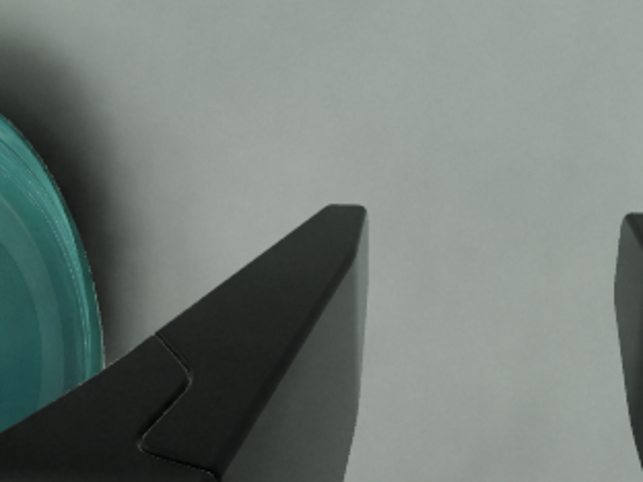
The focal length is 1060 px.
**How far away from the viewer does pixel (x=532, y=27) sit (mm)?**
Around 270 mm

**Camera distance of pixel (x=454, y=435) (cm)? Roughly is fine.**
Around 28 cm

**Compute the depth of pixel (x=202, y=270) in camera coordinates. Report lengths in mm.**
Around 319 mm

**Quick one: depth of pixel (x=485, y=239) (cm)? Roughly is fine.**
Around 28 cm

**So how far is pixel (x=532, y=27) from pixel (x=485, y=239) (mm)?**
Around 57 mm

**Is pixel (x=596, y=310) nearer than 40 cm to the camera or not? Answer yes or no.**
Yes

